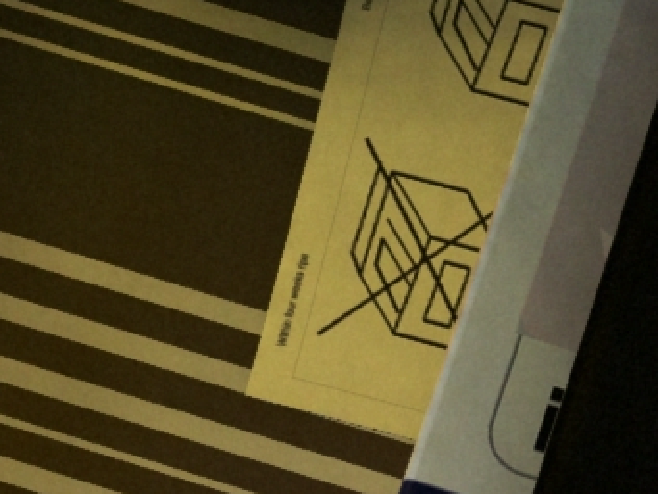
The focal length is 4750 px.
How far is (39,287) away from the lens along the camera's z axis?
26.99 inches

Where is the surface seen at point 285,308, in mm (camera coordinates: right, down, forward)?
(-6, 9, 683)

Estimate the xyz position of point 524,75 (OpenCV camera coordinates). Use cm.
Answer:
(2.9, -2.5, 69.6)

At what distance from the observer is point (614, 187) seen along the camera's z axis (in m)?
0.548

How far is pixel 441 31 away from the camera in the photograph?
69.8cm

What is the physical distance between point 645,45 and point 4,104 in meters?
0.164

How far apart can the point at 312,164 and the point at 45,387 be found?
2.01 inches

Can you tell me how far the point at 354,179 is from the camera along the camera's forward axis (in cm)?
69.0

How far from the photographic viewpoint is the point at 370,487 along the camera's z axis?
67.6cm

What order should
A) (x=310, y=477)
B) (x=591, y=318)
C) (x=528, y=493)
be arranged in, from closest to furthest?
(x=591, y=318) < (x=528, y=493) < (x=310, y=477)

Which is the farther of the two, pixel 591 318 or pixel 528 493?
pixel 528 493

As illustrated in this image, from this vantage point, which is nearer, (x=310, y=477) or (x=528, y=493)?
(x=528, y=493)

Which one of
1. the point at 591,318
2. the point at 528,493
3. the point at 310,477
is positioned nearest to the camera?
the point at 591,318

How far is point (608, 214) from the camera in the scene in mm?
547

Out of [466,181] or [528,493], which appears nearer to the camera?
[528,493]

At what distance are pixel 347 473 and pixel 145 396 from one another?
0.031 metres

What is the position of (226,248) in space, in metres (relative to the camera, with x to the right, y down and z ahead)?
(-0.015, 0.000, 0.688)

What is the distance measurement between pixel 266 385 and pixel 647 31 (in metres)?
0.141

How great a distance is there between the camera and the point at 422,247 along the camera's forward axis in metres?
0.687

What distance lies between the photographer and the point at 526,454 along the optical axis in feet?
1.762

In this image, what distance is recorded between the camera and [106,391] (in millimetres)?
680

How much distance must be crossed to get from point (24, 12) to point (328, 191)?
5.3 cm

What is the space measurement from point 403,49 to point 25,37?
2.19 inches
